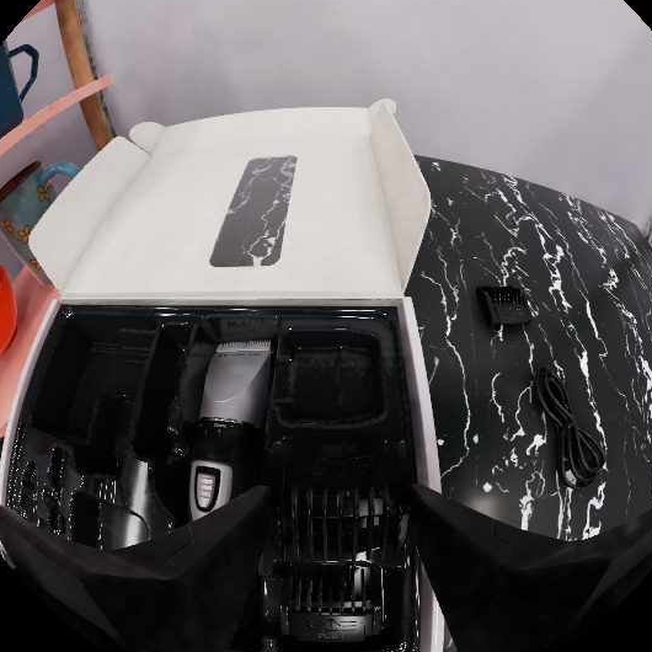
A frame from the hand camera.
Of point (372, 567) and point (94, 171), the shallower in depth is point (372, 567).
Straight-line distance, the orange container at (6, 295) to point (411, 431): 357 millimeters.
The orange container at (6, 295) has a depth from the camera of 154 millimeters.
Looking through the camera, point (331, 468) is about 90 millimeters away.
